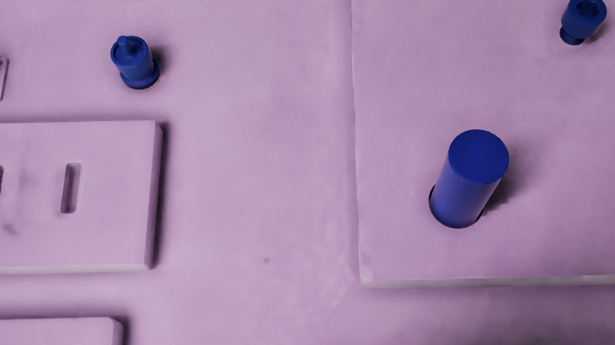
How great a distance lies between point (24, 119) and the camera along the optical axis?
234 millimetres

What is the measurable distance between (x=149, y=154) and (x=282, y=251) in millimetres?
53

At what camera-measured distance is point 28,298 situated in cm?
21.1

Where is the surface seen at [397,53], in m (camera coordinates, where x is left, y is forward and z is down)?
(-0.030, 0.221, -0.040)

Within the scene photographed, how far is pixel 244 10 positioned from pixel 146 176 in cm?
7.5

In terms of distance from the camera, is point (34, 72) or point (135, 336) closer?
point (135, 336)

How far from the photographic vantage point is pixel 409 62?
219 millimetres

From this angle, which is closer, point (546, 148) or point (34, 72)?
point (546, 148)

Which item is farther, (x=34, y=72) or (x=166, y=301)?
(x=34, y=72)

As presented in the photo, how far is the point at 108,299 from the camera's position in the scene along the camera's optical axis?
0.686 feet

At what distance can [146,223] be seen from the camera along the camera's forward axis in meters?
0.208

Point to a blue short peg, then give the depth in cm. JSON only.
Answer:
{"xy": [126, 54], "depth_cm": 22.4}

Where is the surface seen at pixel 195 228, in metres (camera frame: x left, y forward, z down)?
(0.036, 0.216, 0.018)

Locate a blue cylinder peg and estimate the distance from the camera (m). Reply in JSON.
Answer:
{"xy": [473, 184], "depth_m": 0.165}

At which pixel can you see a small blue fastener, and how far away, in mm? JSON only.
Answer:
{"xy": [582, 18], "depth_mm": 206}

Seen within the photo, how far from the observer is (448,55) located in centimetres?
22.0

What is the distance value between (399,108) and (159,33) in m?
0.094

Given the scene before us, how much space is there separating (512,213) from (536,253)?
0.014 meters

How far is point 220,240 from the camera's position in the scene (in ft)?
0.703

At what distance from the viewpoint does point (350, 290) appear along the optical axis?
206 mm
